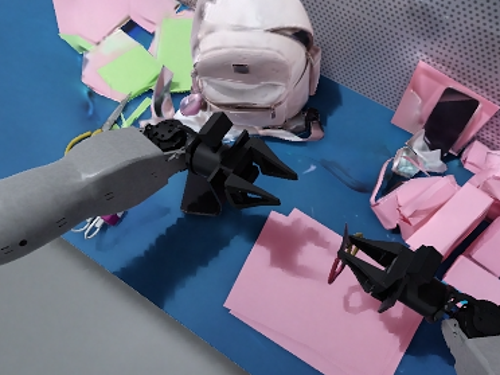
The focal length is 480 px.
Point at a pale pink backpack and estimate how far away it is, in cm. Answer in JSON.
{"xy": [261, 75], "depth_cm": 87.8}
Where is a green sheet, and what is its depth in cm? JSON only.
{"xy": [133, 67], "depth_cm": 109.2}
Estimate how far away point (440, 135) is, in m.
0.945
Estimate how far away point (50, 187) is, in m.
0.642
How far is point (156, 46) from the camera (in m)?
1.122
